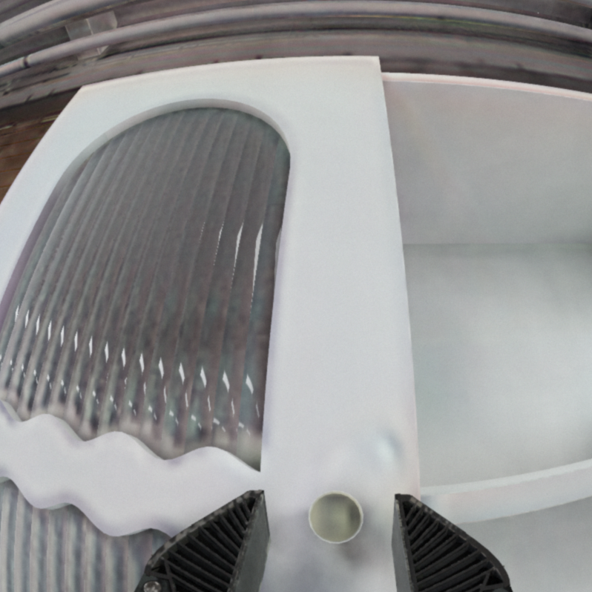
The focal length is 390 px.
<question>After a 8 cm push forward along its pointing axis, is the end effector still shy of the point at (154, 431)?
A: No
B: Yes</question>
<answer>A</answer>
<question>How far do I shift left or right to line up with the point at (154, 431)?
A: 8.1 cm left
B: 8.1 cm right</question>
<answer>A</answer>
<question>In gripper-forward terms, how far away is the point at (80, 498) from the tips, in cm?</question>
<answer>0.7 cm</answer>
<question>What is the depth gap between the gripper fingertips and the point at (18, 283), along the approach direction only?
A: 20.0 cm
B: 5.8 cm
C: 13.2 cm
D: 8.8 cm</question>
<answer>D</answer>
<question>Before grasping the point at (80, 498), what lateral and vertical alignment move is needed?
A: 11.2 cm left / 2.3 cm down
B: 11.2 cm left / 2.3 cm up
C: 11.2 cm right / 2.3 cm down
D: 11.2 cm right / 2.3 cm up</question>
<answer>A</answer>
<question>Is it a move to the right to line the TCP up with the point at (18, 283)?
A: Yes
B: No</question>
<answer>B</answer>
